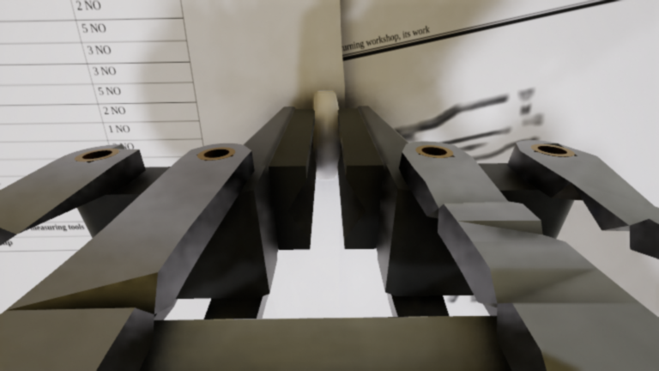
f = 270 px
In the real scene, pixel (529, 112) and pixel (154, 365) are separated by 14 cm, point to point.
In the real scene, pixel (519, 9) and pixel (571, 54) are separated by 3 cm, point to point.
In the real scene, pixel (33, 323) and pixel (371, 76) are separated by 11 cm, point to point.
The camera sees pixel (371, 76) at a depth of 11 cm.
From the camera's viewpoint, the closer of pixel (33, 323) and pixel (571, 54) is pixel (33, 323).
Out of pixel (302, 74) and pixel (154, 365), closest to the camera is pixel (154, 365).
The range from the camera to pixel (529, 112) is 11 cm.
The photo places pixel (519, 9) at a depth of 10 cm.
